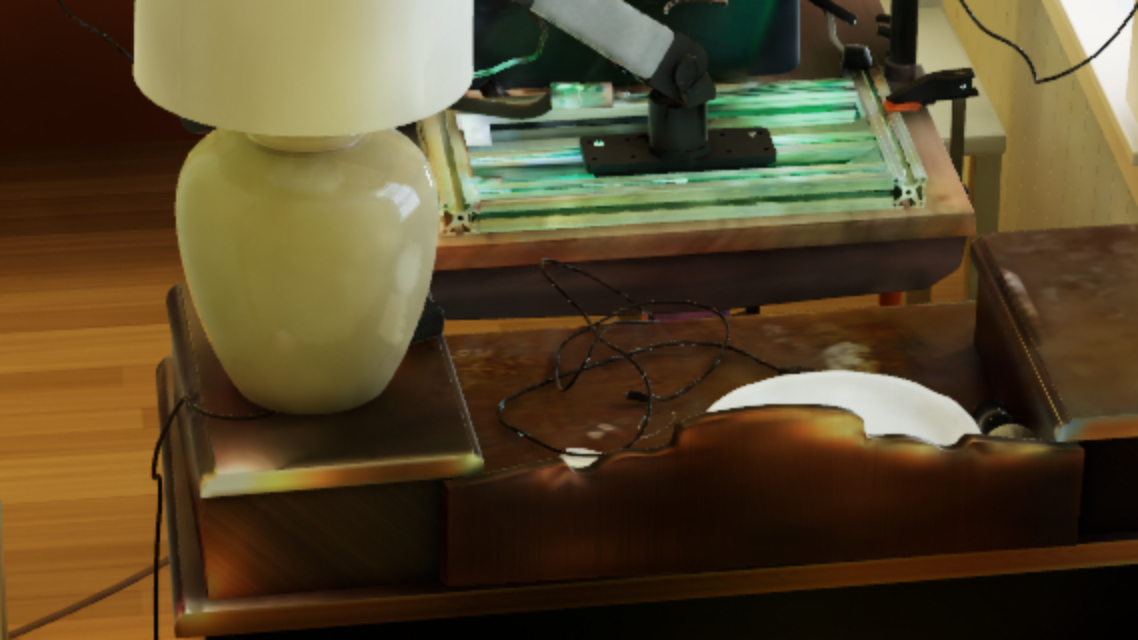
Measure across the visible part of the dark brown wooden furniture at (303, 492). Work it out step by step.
Actual size ≈ 25.5 cm
Endpoints: (194, 522), (479, 446)
Size in pixels = sqrt((479 - 194)^2 + (522 - 446)^2) = 295 px
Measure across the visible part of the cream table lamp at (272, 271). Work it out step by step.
Actual size ≈ 21.4 cm
Endpoints: (184, 271), (431, 271)
Size in pixels = 431 - 184 = 247 px
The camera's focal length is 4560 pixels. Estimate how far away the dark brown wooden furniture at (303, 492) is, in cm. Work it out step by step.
Distance = focal length * actual size / size in pixels = 4560 * 25.5 / 295 = 394.2 cm
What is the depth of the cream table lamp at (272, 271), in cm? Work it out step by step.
Distance = focal length * actual size / size in pixels = 4560 * 21.4 / 247 = 395.1 cm
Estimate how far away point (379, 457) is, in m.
3.936
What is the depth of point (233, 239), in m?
3.898
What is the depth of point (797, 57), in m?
5.008
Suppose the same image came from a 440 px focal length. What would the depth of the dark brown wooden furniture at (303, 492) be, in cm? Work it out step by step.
Distance = focal length * actual size / size in pixels = 440 * 25.5 / 295 = 38.0 cm
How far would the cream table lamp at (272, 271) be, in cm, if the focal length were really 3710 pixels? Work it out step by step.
Distance = focal length * actual size / size in pixels = 3710 * 21.4 / 247 = 321.4 cm
